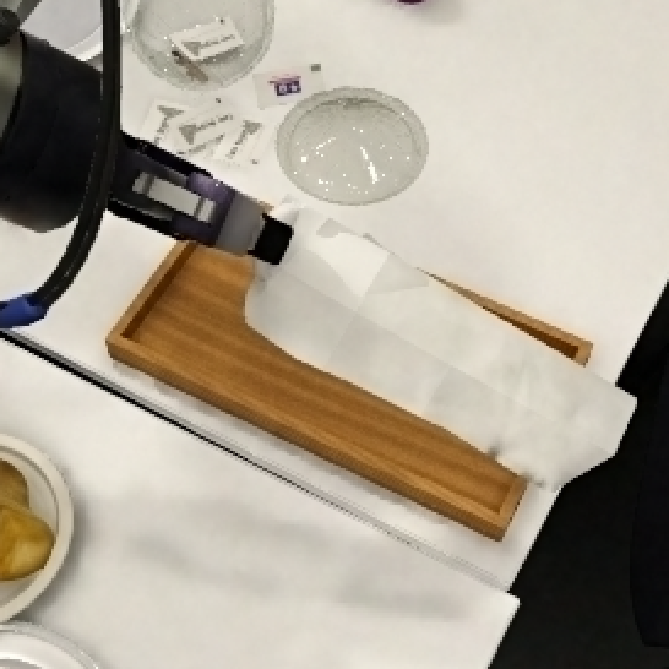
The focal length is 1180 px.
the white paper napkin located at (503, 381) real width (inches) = 2.6
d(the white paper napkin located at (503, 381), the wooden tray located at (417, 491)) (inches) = 7.0
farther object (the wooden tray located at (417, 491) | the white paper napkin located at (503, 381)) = wooden tray
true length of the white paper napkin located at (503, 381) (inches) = 8.8
